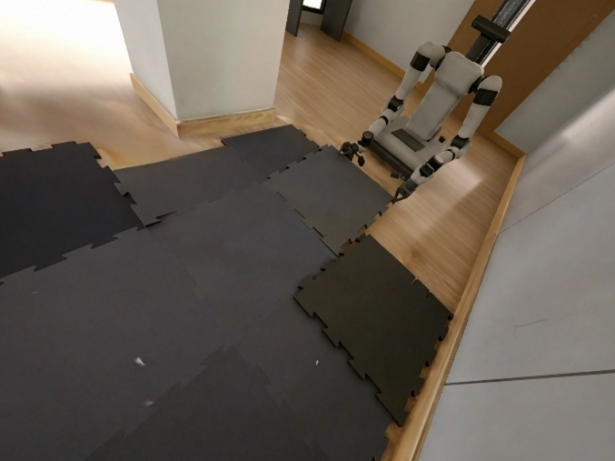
So how far is the spot at 59,101 from the loose black rubber floor tile at 378,328?
a. 59cm b. 158cm c. 96cm d. 259cm
b
The loose black rubber floor tile at 378,328 is how far from the camera?
a. 216cm b. 45cm c. 128cm d. 76cm
d
Please report the distance between the lens and the spot at 200,156.
a. 104cm b. 676cm c. 362cm d. 194cm
a
Along the viewing direction, how far away is the spot at 329,183?
a. 111cm b. 196cm
a
